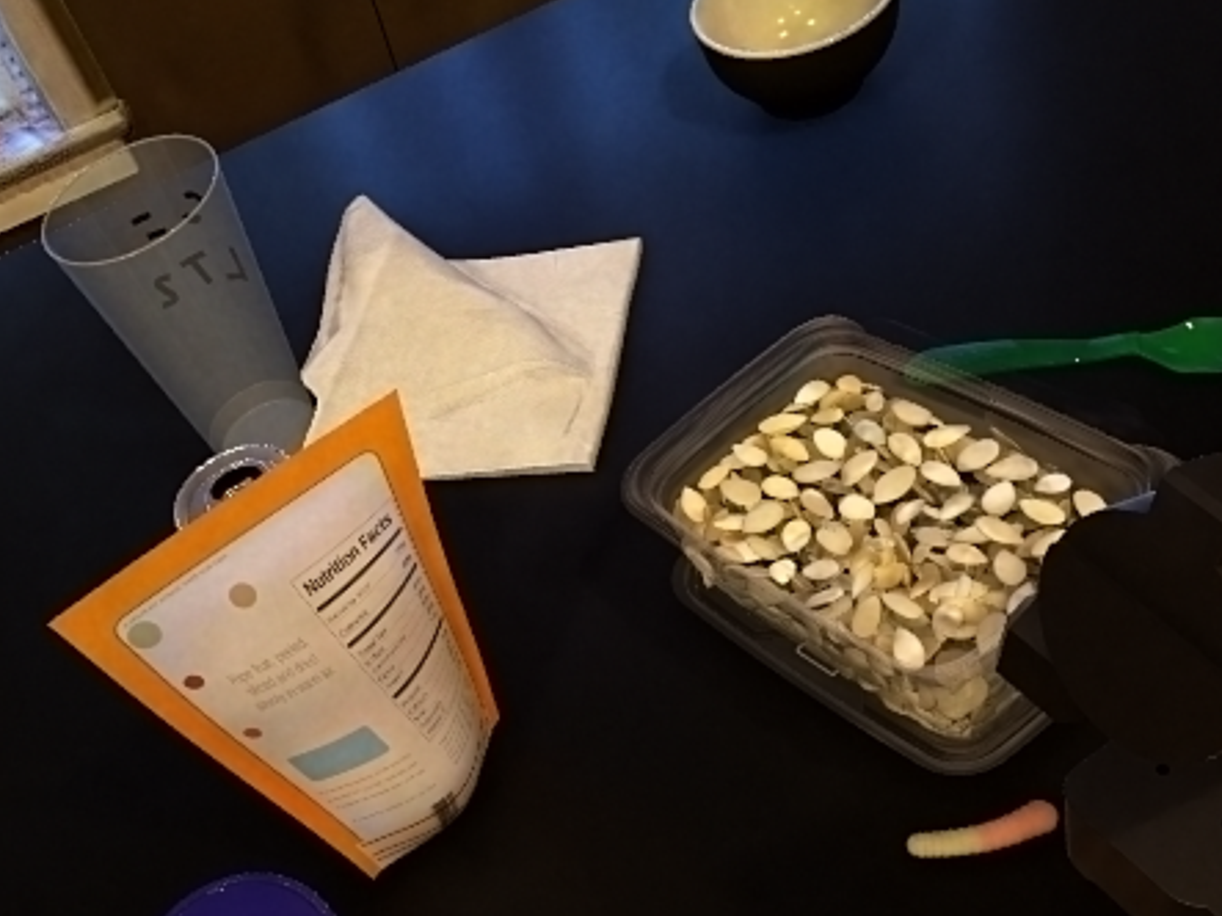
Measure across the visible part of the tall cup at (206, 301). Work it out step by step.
Actual size ~ 7.8 cm
Edge pixels: (119, 335), (264, 279)
Size in pixels = sqrt((264 - 119)**2 + (335 - 279)**2) = 155 px
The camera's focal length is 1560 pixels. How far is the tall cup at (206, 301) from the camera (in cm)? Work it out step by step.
Distance = focal length * actual size / size in pixels = 1560 * 7.8 / 155 = 78.5 cm
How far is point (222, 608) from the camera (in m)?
0.573
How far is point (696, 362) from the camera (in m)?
0.790
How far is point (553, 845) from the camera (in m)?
0.640
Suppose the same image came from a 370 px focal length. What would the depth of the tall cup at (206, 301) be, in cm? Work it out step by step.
Distance = focal length * actual size / size in pixels = 370 * 7.8 / 155 = 18.6 cm
